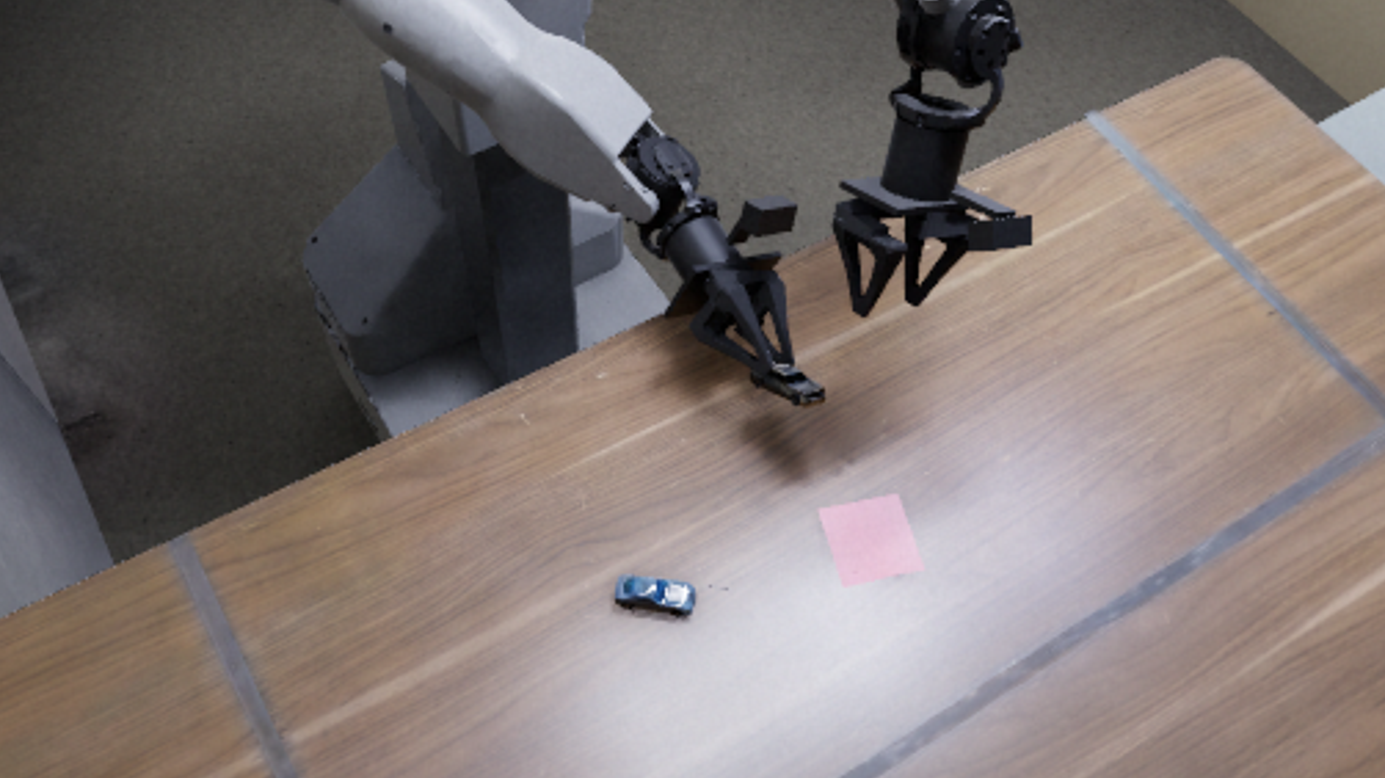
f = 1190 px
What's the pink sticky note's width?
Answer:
around 0.075 m
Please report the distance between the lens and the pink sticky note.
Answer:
around 1.054 m
